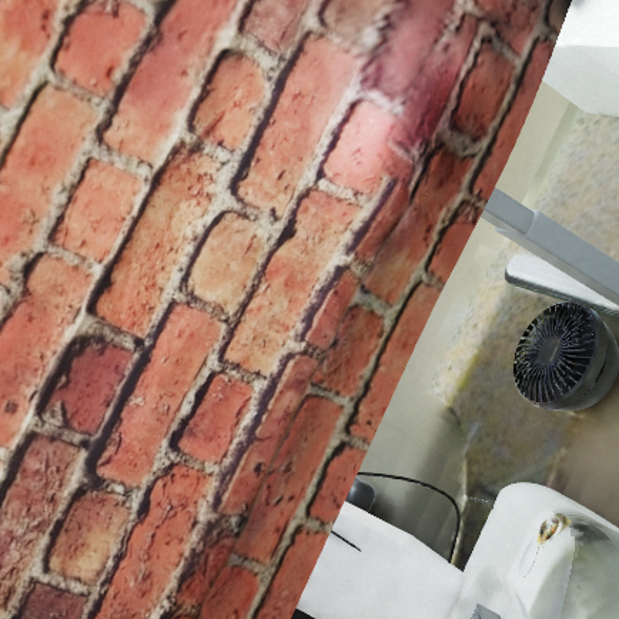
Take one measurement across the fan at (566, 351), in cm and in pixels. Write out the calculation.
Real size ≈ 20.5 cm
Edge pixels: (566, 301), (566, 410)
Size in the image = 410 − 301 = 109 px
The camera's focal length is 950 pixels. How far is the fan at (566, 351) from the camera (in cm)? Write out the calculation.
Depth = focal length × real size / size in the image = 950 × 20.5 / 109 = 178.7 cm
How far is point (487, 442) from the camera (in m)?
1.893
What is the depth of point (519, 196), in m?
2.116
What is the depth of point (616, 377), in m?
1.717
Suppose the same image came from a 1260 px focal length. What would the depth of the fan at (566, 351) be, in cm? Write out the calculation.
Depth = focal length × real size / size in the image = 1260 × 20.5 / 109 = 237.0 cm
